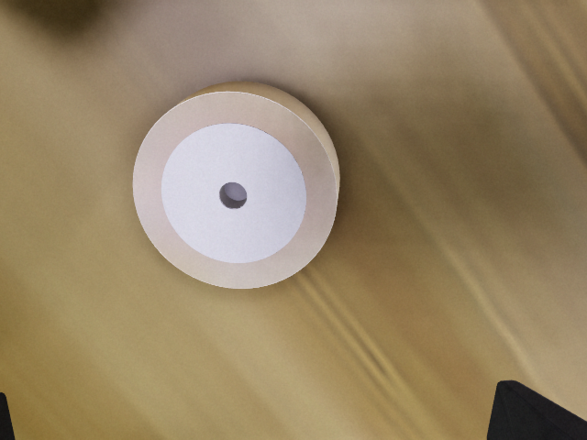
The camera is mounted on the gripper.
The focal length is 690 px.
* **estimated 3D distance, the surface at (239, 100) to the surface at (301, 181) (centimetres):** 4
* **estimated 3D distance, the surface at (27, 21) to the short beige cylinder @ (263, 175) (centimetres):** 11
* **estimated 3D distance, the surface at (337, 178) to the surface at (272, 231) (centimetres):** 3
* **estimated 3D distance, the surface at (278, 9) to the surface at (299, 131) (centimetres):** 5
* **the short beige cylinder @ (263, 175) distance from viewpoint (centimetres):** 26
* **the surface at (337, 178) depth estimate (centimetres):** 26
